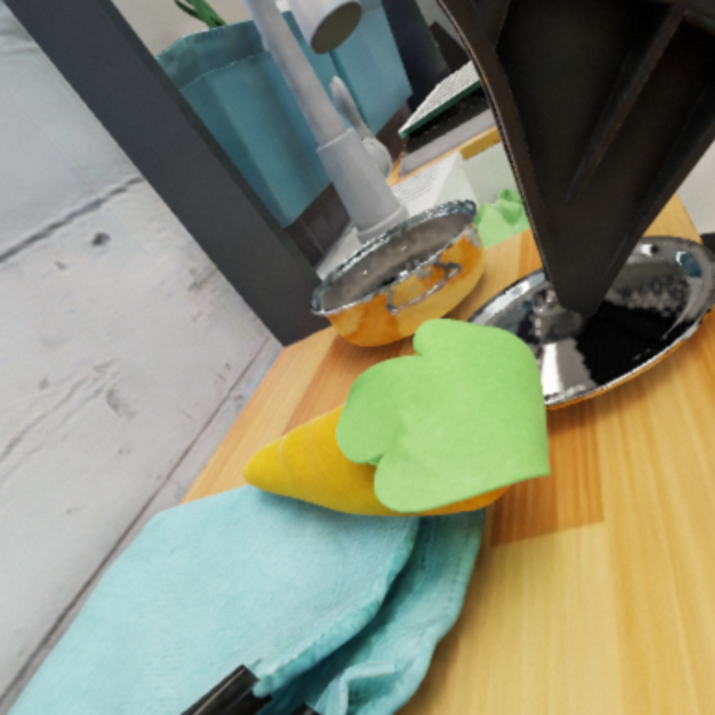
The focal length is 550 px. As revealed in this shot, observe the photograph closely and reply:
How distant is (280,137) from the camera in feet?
1.580

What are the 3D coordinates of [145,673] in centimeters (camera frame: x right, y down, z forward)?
(-5.8, 9.0, 15.0)

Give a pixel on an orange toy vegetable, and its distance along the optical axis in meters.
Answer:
[465,451], 0.100 meters

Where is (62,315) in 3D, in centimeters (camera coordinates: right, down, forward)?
(-12.3, -1.1, 27.6)

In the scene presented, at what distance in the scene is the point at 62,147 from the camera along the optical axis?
1.040 feet

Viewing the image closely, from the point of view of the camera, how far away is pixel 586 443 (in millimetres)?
143

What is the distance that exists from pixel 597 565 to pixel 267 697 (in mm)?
74

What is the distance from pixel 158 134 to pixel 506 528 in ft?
0.939

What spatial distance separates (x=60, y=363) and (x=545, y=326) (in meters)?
0.204

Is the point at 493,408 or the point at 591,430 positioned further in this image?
the point at 591,430

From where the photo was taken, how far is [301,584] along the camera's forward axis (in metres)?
0.153

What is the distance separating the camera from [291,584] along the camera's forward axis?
0.156 m

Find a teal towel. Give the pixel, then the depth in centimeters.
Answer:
(230, 604), 16.3 centimeters

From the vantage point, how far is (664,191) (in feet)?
0.475

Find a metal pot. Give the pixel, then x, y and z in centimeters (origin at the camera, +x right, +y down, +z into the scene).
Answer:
[391,288], at (1.9, -2.6, 25.5)

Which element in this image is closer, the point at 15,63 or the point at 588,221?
the point at 588,221

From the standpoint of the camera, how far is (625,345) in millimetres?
155

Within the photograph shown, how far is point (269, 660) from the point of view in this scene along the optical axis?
0.109m

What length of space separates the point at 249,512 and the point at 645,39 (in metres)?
0.178
